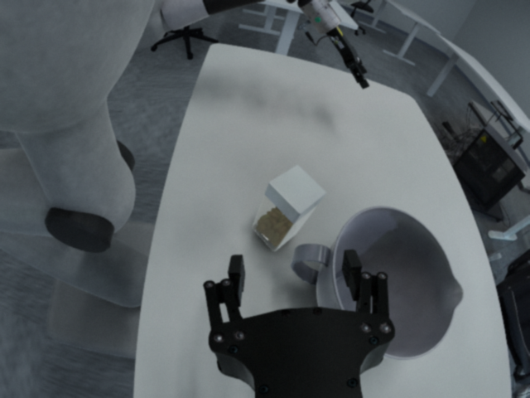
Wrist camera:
<question>Let me know the depth of the white lid. In cm, please.</question>
<answer>33.3 cm</answer>
<question>gripper to the white lid: go left or go right?</question>
<answer>right</answer>
<question>Give me the side offset to the spot at (76, 141), measured from the fingertips. In cm, please.</question>
<answer>20.1 cm to the left</answer>
